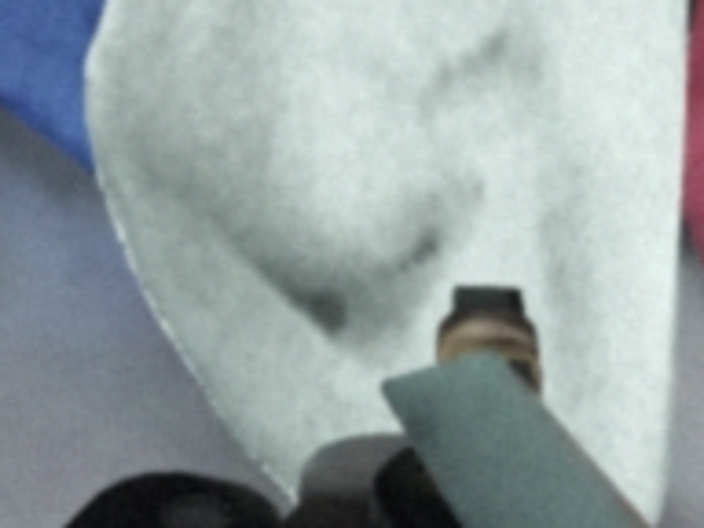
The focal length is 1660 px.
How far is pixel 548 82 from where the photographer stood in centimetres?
26.3

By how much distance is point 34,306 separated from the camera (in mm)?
299

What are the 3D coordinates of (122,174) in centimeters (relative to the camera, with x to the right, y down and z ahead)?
(-3.9, -1.5, 28.4)

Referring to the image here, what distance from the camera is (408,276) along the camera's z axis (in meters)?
0.29

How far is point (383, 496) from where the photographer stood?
118 mm

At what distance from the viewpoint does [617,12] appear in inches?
9.59

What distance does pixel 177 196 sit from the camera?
0.29 m

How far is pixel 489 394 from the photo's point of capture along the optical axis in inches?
4.45

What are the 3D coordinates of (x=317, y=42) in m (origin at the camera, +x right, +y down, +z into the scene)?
(-0.006, -0.038, 0.283)

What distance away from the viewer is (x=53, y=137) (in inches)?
12.87

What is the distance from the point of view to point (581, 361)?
0.866ft

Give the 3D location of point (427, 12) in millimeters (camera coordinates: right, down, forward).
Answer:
(12, -41, 271)
